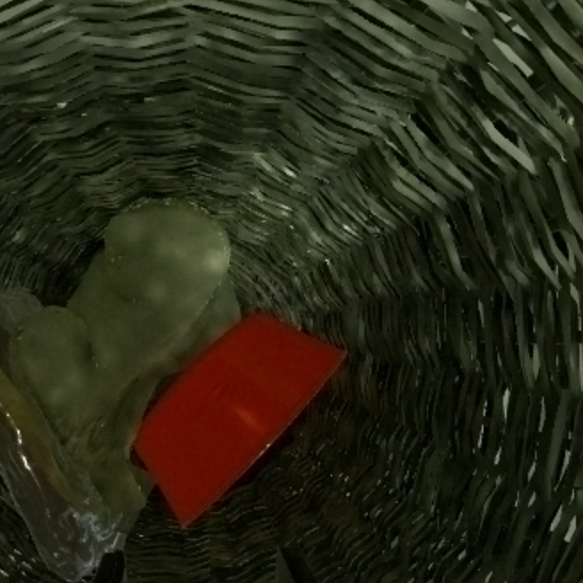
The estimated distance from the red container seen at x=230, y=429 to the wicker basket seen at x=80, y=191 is 13 cm.
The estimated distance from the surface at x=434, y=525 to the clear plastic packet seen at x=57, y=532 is 16 cm.
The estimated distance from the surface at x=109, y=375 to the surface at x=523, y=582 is 18 cm.
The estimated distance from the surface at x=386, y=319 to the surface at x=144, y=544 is 18 cm.
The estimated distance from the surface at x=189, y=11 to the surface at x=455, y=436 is 16 cm.
